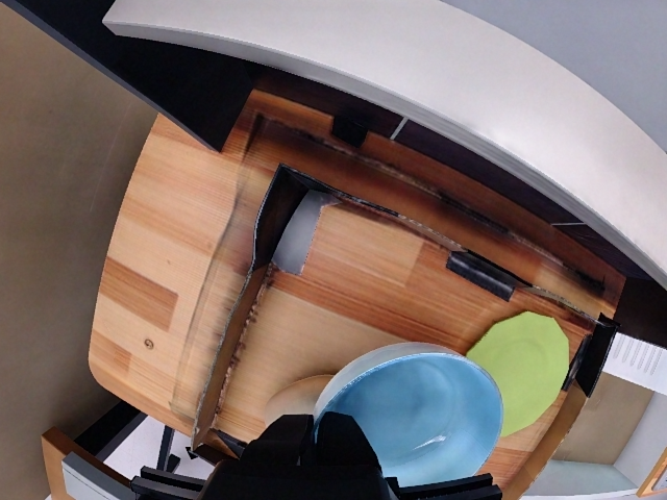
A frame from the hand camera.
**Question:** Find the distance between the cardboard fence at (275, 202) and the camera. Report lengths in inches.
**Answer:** Its depth is about 6.5 in.

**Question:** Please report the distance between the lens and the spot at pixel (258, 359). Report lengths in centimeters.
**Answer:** Maybe 18.8 cm.

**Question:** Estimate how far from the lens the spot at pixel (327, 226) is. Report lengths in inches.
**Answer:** Close to 7.2 in.

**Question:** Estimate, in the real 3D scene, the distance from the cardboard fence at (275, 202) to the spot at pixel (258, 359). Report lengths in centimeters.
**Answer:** The distance is about 9.8 cm.

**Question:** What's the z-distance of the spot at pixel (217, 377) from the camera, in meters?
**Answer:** Roughly 0.174 m from the viewpoint.

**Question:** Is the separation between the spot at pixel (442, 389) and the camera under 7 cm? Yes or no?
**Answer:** no

